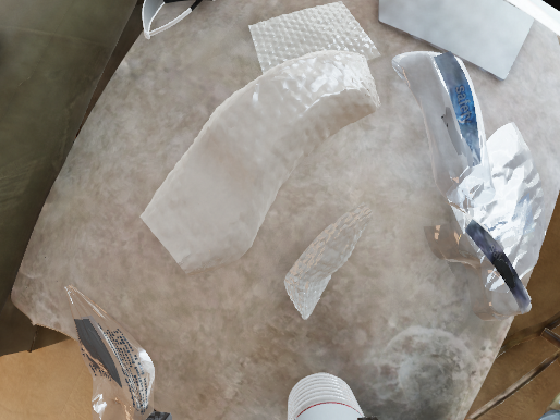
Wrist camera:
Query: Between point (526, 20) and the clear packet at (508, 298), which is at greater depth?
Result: point (526, 20)
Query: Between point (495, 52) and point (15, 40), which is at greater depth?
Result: point (495, 52)
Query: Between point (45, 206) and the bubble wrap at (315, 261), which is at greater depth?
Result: point (45, 206)
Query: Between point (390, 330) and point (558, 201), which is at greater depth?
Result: point (558, 201)
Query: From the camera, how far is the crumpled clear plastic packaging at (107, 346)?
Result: 13.9 in
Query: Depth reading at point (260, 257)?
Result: 14.6 in
